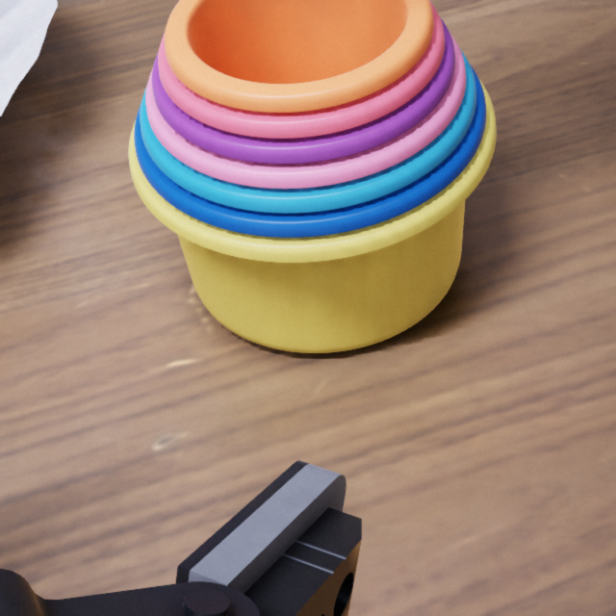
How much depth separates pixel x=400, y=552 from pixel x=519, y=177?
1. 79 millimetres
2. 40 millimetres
1. 79 millimetres
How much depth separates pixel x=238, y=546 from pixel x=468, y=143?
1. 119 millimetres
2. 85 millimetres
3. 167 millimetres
1. 119 millimetres
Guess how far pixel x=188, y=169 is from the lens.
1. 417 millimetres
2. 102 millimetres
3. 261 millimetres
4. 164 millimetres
3. 261 millimetres
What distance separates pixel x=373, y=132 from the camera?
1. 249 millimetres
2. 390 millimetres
1. 249 millimetres
